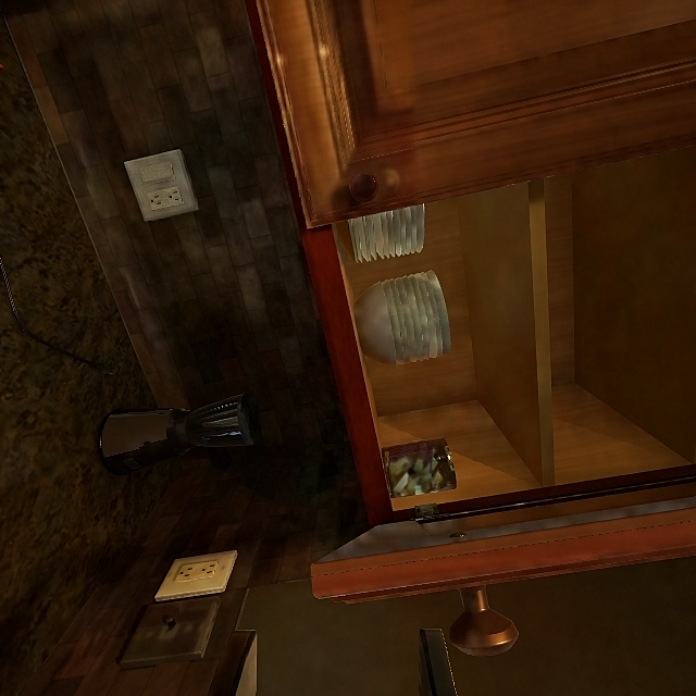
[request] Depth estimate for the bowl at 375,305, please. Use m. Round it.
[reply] 0.61 meters
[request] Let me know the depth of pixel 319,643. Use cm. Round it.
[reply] 49 centimeters
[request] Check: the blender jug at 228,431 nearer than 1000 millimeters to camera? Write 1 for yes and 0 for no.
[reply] 1
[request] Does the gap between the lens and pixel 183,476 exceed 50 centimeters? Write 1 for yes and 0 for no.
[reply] 1
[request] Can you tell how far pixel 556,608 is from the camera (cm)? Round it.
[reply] 47 centimeters
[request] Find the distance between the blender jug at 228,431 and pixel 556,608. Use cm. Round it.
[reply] 58 centimeters
